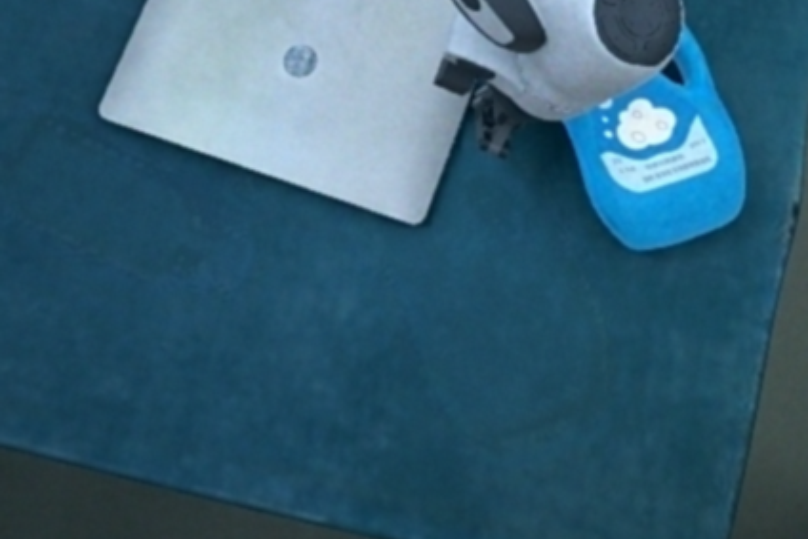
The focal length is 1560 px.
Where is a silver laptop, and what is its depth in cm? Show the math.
Pixel: (359, 42)
Opposite edges: (143, 9), (463, 119)
Span in pixels = sqrt((463 - 143)^2 + (119 - 9)^2) = 338 px
True span: about 30.4 cm
Distance from the camera = focal length * true span / span in pixels = 1560 * 30.4 / 338 = 140.3 cm
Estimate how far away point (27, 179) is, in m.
1.362
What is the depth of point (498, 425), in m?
1.285
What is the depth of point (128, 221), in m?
1.348
